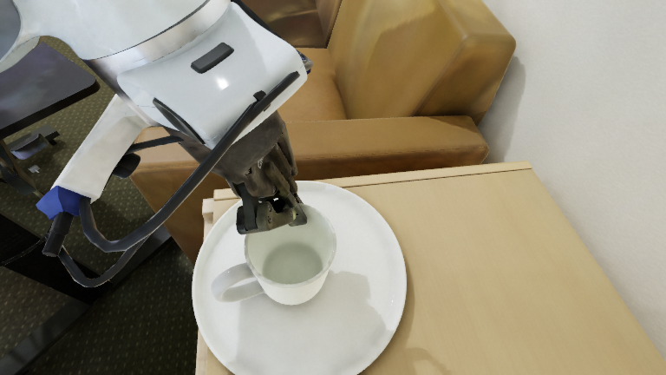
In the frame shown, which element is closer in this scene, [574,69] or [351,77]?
[574,69]

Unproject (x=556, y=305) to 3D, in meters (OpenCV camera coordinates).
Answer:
(0.298, 0.157, 0.399)

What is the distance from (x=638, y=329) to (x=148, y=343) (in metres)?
1.183

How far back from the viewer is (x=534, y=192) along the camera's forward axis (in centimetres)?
50.6

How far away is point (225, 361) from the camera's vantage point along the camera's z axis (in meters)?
0.311

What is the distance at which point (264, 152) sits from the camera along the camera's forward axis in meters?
0.220

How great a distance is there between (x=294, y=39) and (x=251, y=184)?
1.219 m

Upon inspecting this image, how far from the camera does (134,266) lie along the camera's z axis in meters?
1.013

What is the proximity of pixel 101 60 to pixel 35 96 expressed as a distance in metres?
0.559

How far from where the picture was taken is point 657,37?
0.387m

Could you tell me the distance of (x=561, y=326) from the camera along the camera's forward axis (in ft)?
1.257

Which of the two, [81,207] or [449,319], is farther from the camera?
[449,319]

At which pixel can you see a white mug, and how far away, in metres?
(277, 253), 0.380 metres

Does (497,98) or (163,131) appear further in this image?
(497,98)

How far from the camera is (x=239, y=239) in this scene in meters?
0.403

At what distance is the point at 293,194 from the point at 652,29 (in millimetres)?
514

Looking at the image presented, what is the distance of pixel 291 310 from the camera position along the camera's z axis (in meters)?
0.358

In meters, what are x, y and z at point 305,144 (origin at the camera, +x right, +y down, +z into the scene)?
(-0.052, -0.082, 0.568)
